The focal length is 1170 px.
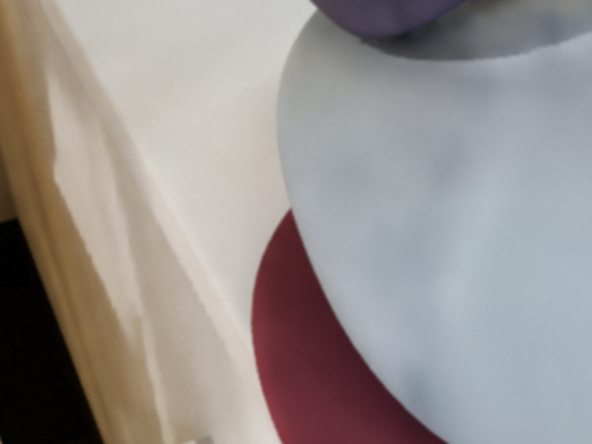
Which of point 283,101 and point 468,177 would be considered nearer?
point 468,177

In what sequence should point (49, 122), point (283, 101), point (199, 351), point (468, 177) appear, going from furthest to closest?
point (49, 122) → point (199, 351) → point (283, 101) → point (468, 177)

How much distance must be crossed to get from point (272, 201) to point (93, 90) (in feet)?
0.307

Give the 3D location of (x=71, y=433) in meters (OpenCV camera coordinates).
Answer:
(-0.246, 0.232, 1.273)

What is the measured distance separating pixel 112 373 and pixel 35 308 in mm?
661

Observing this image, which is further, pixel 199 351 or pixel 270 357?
pixel 199 351

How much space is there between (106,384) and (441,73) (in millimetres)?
678

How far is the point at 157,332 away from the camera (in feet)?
1.724

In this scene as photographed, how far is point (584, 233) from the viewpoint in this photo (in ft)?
0.732

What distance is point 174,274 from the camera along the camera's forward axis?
0.433 m

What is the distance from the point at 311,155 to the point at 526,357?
6.2cm

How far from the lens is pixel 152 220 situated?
445mm

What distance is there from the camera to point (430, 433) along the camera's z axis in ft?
0.753

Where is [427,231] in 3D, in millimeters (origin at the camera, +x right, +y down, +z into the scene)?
(26, 2, 230)

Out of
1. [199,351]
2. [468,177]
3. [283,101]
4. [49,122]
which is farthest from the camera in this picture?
[49,122]

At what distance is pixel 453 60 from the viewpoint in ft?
0.814

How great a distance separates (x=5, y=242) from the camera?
1.424 metres

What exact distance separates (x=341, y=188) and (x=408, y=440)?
52mm

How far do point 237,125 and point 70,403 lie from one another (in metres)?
1.035

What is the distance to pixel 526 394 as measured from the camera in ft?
0.711

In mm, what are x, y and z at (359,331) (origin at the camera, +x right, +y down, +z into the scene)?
(12, 21, 225)

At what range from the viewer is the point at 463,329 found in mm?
222
